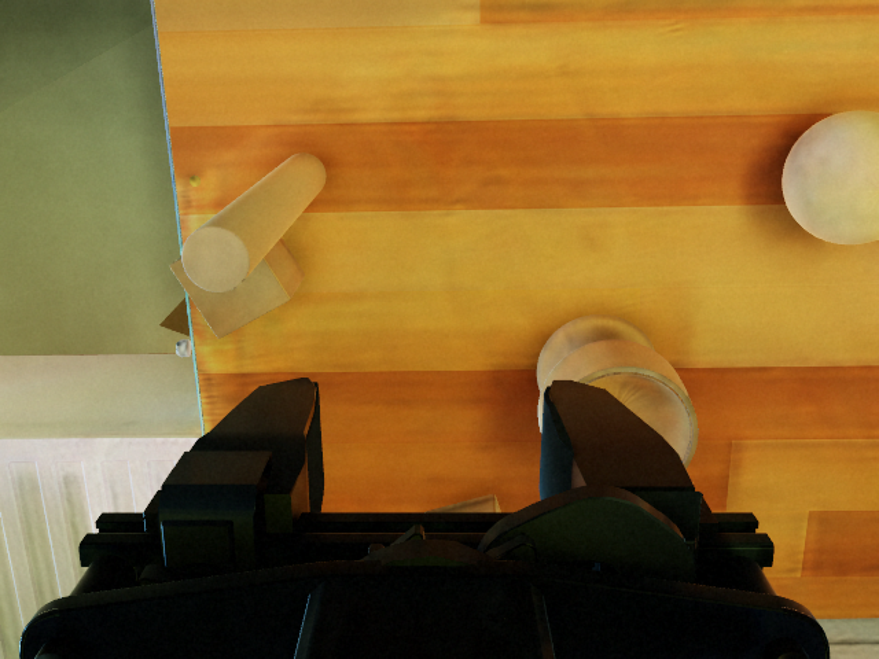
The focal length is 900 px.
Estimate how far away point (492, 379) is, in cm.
33.3
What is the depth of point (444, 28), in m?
0.29
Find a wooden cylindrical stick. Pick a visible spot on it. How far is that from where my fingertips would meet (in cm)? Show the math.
Where the fingertips would meet: at (431, 437), depth ≈ 17.6 cm
Wooden cylindrical stick: at (228, 251), depth ≈ 19.9 cm
Forward = object depth − fingertip depth = 19.9 − 17.6 = 2.3 cm
Right of the fingertips ≈ -4.5 cm
Down from the fingertips ≈ -3.8 cm
Total distance = √(forward² + right² + down²) = √(2.3² + (-4.5)² + (-3.8)²) = 6.3 cm
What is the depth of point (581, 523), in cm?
11.8
